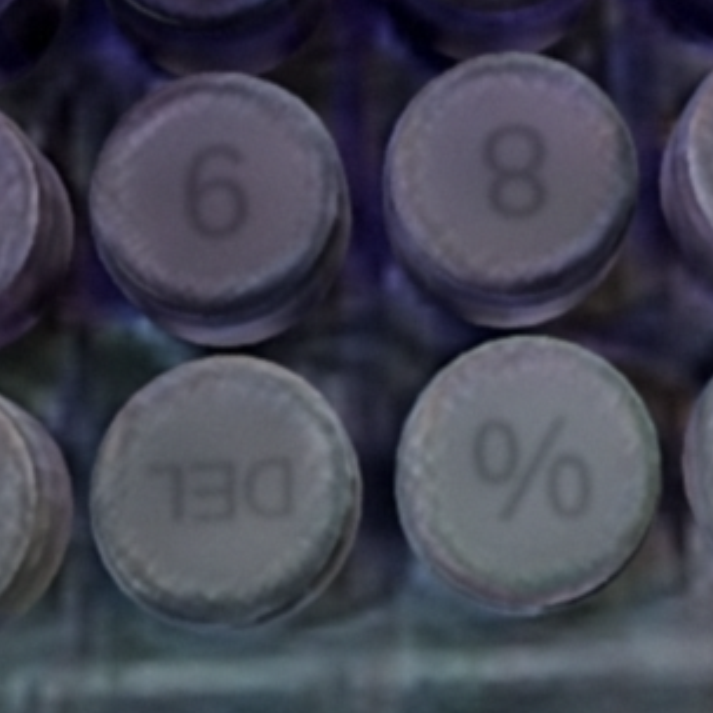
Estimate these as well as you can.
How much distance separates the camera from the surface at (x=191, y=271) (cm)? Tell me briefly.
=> Roughly 9.7 cm.
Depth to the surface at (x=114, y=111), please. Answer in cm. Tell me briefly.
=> 11.1 cm.
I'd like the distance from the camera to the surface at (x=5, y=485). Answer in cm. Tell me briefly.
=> About 9.7 cm from the camera.
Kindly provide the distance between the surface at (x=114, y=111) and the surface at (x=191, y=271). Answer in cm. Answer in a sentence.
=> They're about 2.1 cm apart.
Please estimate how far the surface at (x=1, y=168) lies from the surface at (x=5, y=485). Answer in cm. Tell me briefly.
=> Roughly 2.1 cm.
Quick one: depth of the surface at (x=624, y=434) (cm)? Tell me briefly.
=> Looks like 9.3 cm.
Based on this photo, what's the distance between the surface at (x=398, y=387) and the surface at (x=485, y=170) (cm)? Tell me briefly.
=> Approximately 1.9 cm.
